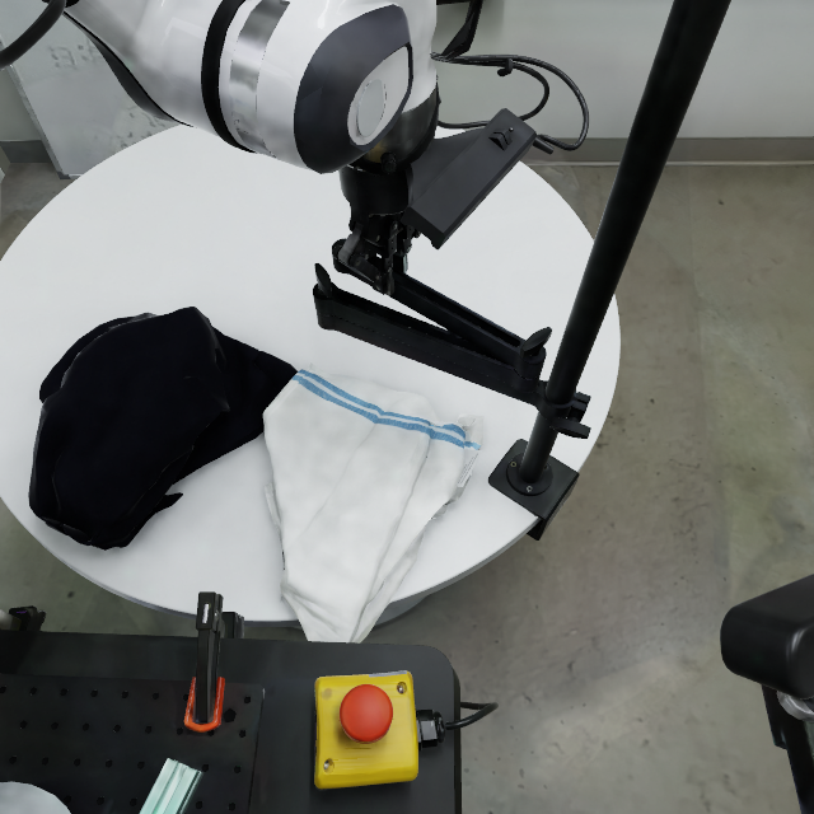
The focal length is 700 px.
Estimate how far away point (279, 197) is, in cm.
109.2
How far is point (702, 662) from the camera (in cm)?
140.5
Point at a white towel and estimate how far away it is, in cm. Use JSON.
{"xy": [405, 471], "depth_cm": 77.6}
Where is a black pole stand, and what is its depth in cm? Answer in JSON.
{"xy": [679, 42], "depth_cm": 36.4}
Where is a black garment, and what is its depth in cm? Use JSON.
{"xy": [103, 407], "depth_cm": 79.4}
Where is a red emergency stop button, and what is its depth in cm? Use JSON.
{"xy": [369, 711], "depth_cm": 48.2}
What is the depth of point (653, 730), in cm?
133.7
